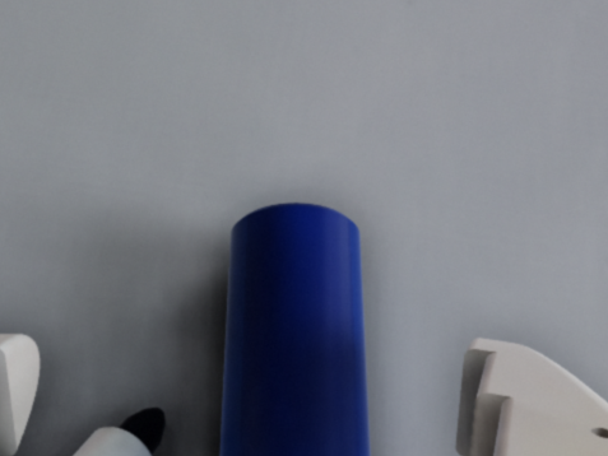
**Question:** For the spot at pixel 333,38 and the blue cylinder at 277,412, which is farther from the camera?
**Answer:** the spot at pixel 333,38

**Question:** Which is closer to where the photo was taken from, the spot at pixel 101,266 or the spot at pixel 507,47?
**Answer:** the spot at pixel 101,266

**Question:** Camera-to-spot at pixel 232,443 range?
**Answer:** about 7.8 cm

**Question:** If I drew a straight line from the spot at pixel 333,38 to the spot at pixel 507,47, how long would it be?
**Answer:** about 2.8 cm

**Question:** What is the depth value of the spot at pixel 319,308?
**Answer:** about 8.2 cm

